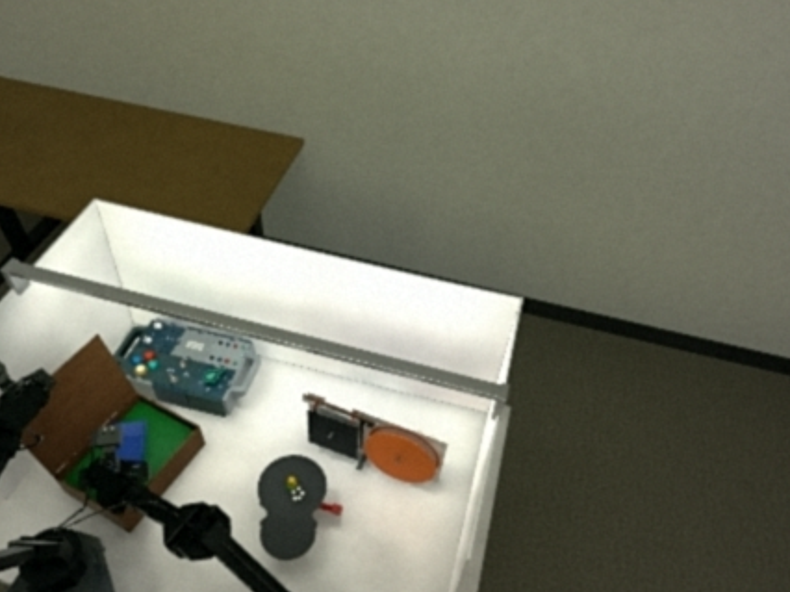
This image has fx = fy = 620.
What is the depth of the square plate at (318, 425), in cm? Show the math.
True size: about 13.8 cm
Opposite edges: (307, 426), (357, 444)
Size in the image = sqrt((357 - 307)^2 + (444 - 426)^2) = 53 px
Depth = focal length * true size / size in the image = 620 * 13.8 / 53 = 161.4 cm
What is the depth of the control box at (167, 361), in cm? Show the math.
True size: about 40.3 cm
Opposite edges: (116, 349), (251, 382)
Size in the image = sqrt((251 - 116)^2 + (382 - 349)^2) = 139 px
Depth = focal length * true size / size in the image = 620 * 40.3 / 139 = 179.8 cm
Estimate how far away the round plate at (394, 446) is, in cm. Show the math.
True size: about 18.7 cm
Opposite edges: (365, 440), (433, 474)
Size in the image = sqrt((433 - 365)^2 + (474 - 440)^2) = 76 px
Depth = focal length * true size / size in the image = 620 * 18.7 / 76 = 152.6 cm
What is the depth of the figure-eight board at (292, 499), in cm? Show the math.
True size: about 25.3 cm
Opposite edges: (292, 455), (292, 559)
Size in the image = 559 - 455 = 104 px
Depth = focal length * true size / size in the image = 620 * 25.3 / 104 = 150.8 cm
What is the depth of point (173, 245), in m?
1.61
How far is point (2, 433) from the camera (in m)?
1.09
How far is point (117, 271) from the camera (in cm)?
175.8
